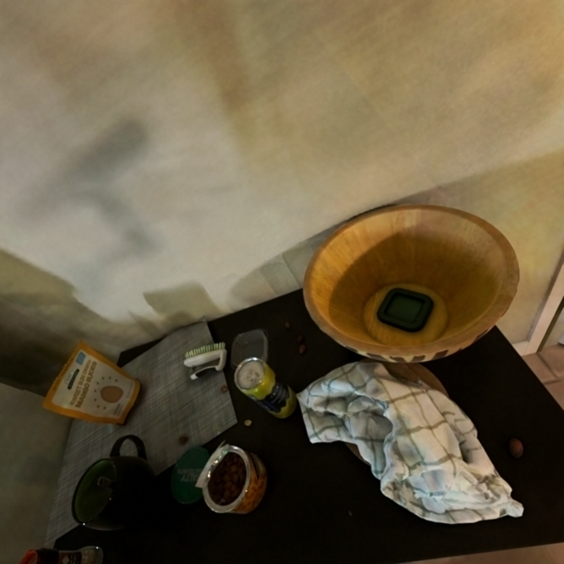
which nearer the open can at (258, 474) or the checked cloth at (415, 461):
The checked cloth
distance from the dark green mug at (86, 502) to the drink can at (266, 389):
0.380 meters
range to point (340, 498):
0.415 meters
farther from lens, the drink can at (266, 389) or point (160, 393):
Point (160, 393)
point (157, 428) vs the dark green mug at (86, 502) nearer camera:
The dark green mug at (86, 502)
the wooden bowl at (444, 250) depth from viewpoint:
0.510 meters
